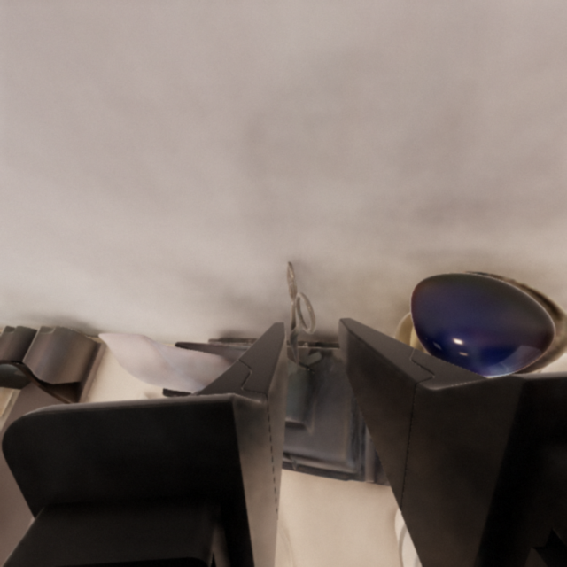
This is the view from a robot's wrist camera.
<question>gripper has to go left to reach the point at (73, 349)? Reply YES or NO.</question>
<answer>YES</answer>
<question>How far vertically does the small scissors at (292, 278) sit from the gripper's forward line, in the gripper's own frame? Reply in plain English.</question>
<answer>Jog 0.011 m up.</answer>
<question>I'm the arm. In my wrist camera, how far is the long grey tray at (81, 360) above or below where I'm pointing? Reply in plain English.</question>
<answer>0.138 m down in the wrist view.</answer>
